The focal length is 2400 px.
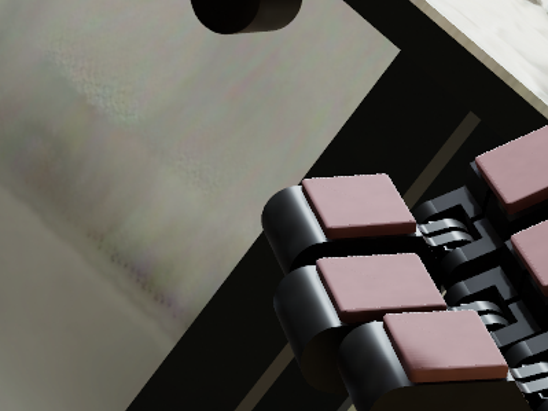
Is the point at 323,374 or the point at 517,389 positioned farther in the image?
the point at 323,374

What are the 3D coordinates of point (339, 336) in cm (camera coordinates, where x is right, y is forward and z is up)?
(1.2, 44.9, -2.4)

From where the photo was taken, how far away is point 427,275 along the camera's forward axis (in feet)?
1.52

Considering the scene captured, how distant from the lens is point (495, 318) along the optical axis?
0.47 metres

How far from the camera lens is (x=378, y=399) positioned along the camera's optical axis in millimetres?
419

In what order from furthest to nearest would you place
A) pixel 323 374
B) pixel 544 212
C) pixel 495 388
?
pixel 544 212, pixel 323 374, pixel 495 388

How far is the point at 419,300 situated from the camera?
0.45 metres

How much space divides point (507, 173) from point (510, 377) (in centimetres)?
8.0

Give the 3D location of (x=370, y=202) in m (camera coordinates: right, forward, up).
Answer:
(0.020, 0.488, 0.001)

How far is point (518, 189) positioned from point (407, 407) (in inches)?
3.22

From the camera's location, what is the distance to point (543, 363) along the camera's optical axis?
17.39 inches

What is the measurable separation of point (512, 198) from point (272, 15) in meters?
0.06

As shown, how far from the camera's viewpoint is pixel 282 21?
1.651 feet

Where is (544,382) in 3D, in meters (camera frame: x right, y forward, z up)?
(0.049, 0.435, -0.032)

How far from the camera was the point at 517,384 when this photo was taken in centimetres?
43.4

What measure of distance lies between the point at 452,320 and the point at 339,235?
0.156ft

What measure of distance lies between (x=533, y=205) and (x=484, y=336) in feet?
0.19

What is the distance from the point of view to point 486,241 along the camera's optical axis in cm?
48.9

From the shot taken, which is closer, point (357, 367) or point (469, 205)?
point (357, 367)

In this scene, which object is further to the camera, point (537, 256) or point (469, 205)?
point (469, 205)

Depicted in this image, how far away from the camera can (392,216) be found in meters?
0.48

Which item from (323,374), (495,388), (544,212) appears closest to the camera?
(495,388)
